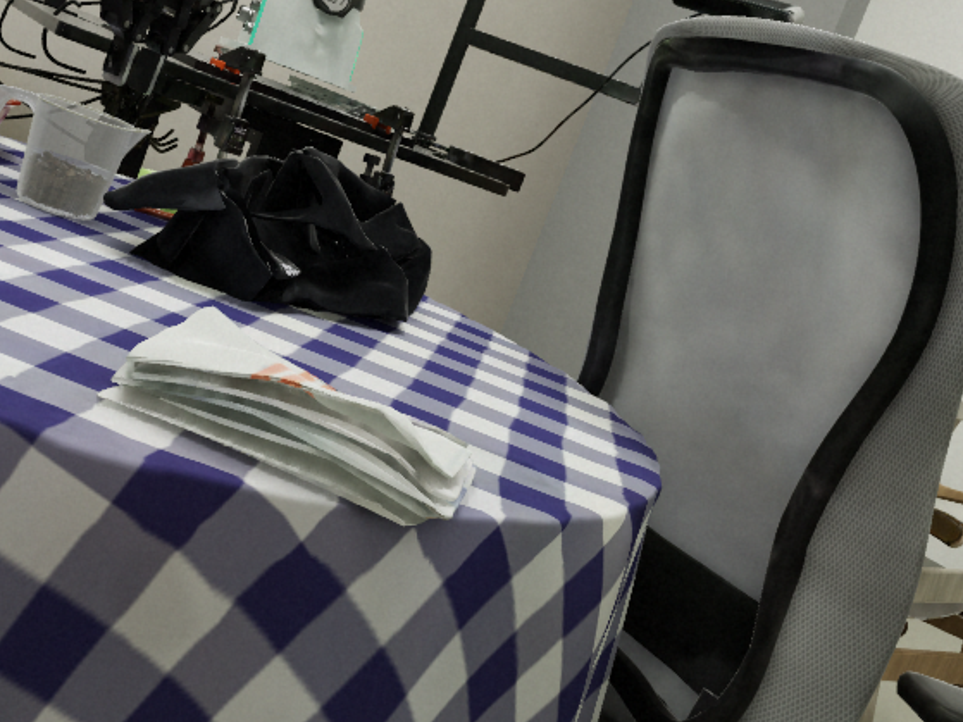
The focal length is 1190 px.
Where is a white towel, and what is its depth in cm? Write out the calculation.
Location: (383, 462)
Edges: (139, 344), (470, 485)
Size in pixels = √((470 - 139)² + (485 - 344)²) = 360 px
Physical size ≈ 18.4 cm
Depth = focal length × physical size / size in pixels = 1190 × 18.4 / 360 = 60.8 cm
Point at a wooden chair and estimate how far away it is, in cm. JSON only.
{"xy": [962, 583], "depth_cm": 213.3}
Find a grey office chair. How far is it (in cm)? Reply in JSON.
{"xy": [745, 683], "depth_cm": 91.6}
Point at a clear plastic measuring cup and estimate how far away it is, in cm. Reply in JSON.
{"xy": [76, 136], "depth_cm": 96.1}
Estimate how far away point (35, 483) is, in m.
0.499
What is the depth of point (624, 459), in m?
0.890
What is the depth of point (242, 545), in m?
0.539
